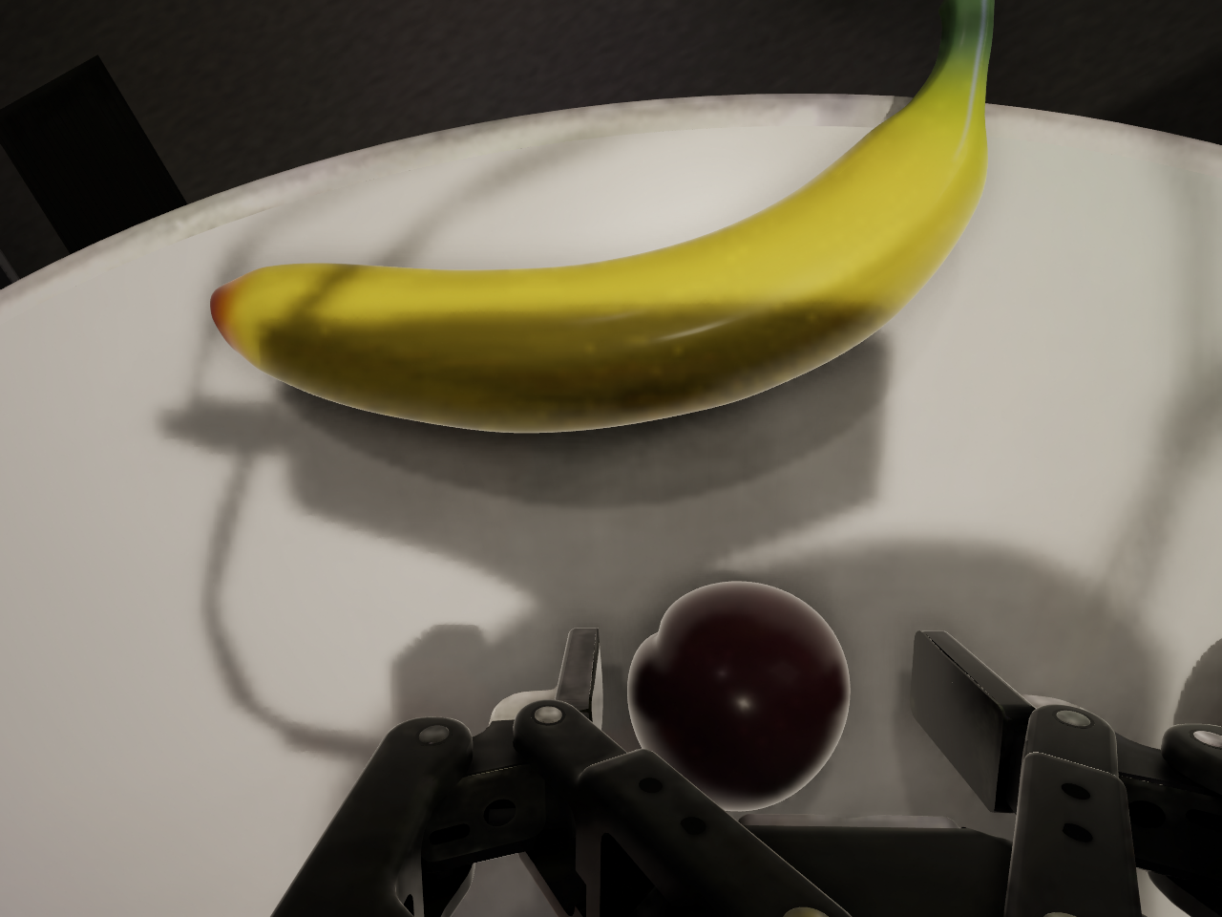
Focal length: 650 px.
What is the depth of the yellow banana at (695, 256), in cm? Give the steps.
Physical size ≈ 14.6 cm
Edge pixels: (330, 400), (986, 143)
Size in pixels = √((986 − 330)² + (400 − 143)²) = 705 px
Distance = focal length × physical size ÷ size in pixels = 650 × 14.6 ÷ 705 = 13.5 cm
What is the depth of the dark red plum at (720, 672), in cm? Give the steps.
Physical size ≈ 4.3 cm
Edge pixels: (659, 627), (830, 755)
Size in pixels = √((830 − 659)² + (755 − 627)²) = 214 px
Distance = focal length × physical size ÷ size in pixels = 650 × 4.3 ÷ 214 = 13.1 cm
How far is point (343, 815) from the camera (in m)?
0.087
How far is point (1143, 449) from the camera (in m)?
0.170
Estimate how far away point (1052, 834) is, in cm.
7.8
